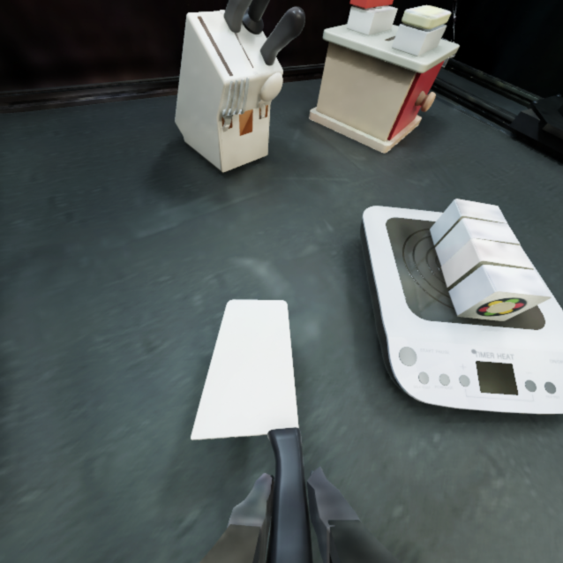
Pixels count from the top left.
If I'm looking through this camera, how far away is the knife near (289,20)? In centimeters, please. Looks like 19.8 centimetres.
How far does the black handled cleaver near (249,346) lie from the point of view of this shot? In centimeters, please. 14.3 centimetres.
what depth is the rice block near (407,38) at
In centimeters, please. It's roughly 29.4 centimetres from the lens.
